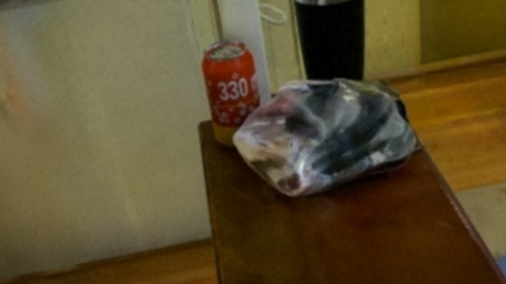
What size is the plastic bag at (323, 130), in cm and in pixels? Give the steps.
Actual size ≈ 21.1 cm
Opposite edges: (241, 155), (404, 107)
Size in the image = √((404 - 241)² + (155 - 107)²) = 170 px
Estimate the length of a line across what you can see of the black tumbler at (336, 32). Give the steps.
Actual size ≈ 8.3 cm
Opposite edges: (299, 36), (365, 29)
Size in the image = √((365 - 299)² + (36 - 29)²) = 66 px
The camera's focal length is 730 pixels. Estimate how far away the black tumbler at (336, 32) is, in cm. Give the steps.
Distance = focal length × actual size / size in the image = 730 × 8.3 / 66 = 91.8 cm
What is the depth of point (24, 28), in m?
1.976
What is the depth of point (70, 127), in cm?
216.6
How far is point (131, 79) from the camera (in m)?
2.107
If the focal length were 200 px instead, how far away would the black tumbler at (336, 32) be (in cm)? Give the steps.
Distance = focal length × actual size / size in the image = 200 × 8.3 / 66 = 25.2 cm
